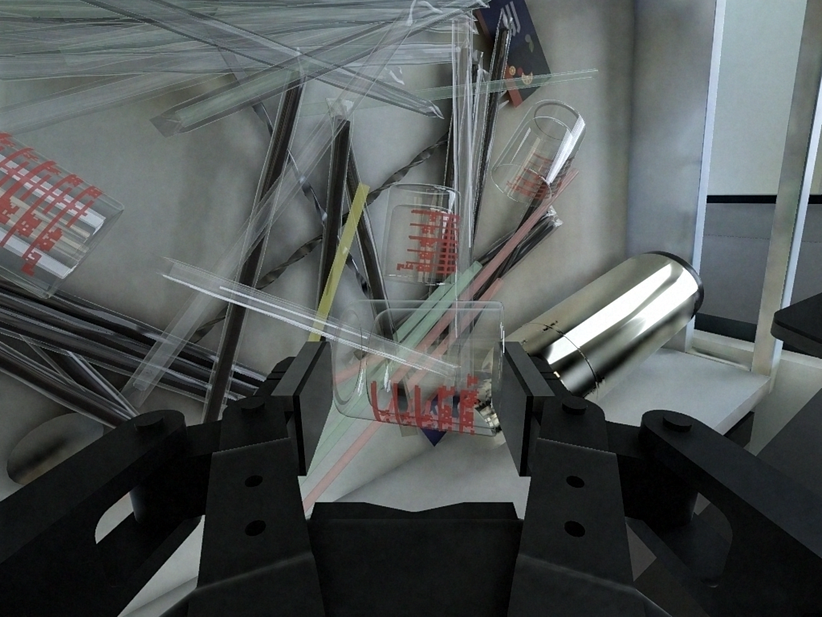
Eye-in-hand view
Prompt: does the gripper's pointing line pass within 4 cm of the clear straws near (x=217, y=285)
(yes/no)
Response: no

Prompt: Give the fingertip-relative position of the clear straw near (x=62, y=66), gripper frame.
Response: 11.7 cm to the left, 9.4 cm up and 3.9 cm forward in the gripper frame.

Prompt: Give the lateral move that would center the gripper on the black straw near (x=83, y=351).
Response: Around 13.5 cm to the left.

